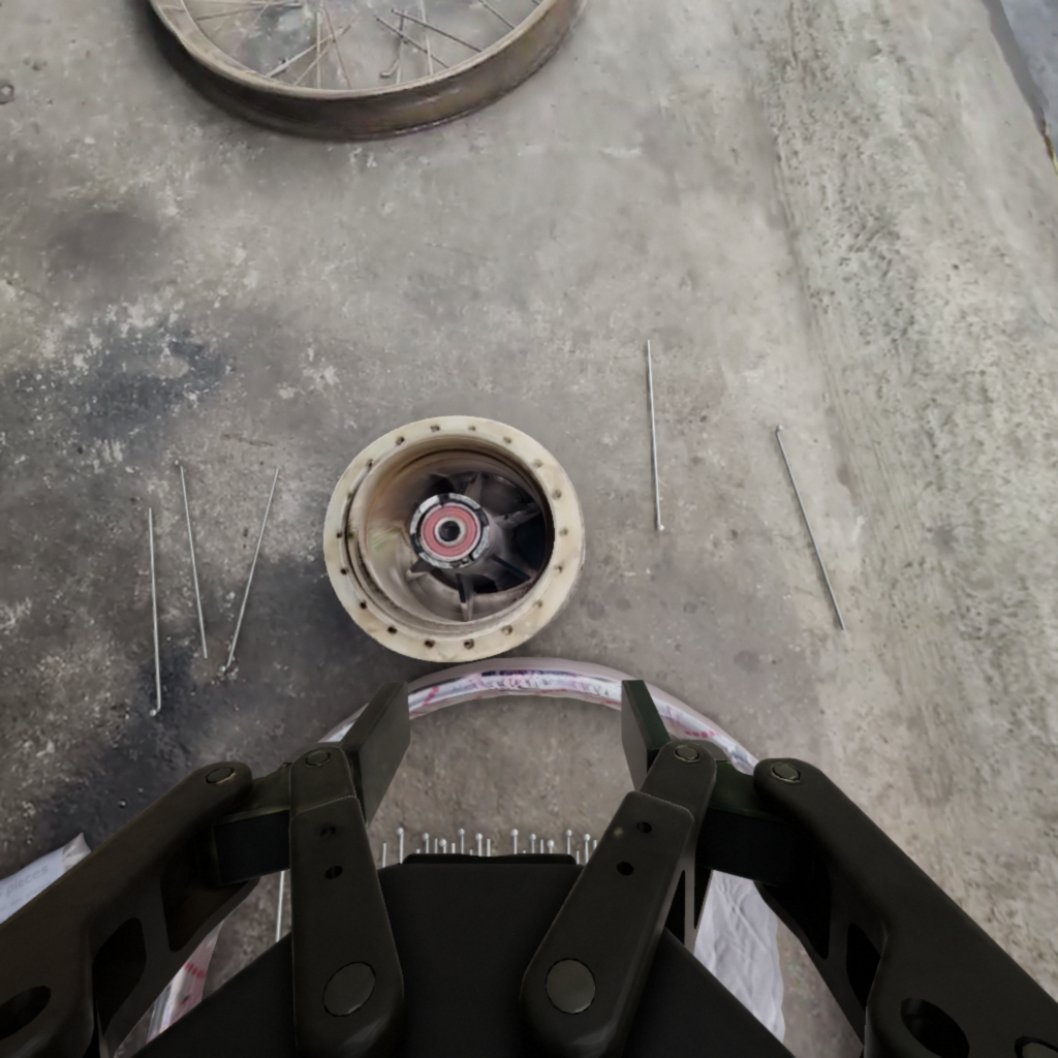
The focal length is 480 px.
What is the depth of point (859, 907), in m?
0.072
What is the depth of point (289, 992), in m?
0.061
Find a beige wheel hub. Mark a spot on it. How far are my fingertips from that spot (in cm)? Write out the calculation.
Where the fingertips would meet: at (516, 700), depth ≈ 15.7 cm
Beige wheel hub: at (442, 573), depth ≈ 35.6 cm
Ahead = object depth - fingertip depth = 35.6 - 15.7 = 19.9 cm
Right of the fingertips ≈ -6.0 cm
Down from the fingertips ≈ -2.3 cm
Straight-line distance = √(ahead² + right² + down²) = √(19.9² + (-6.0)² + (-2.3)²) = 20.9 cm
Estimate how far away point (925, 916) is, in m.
0.065
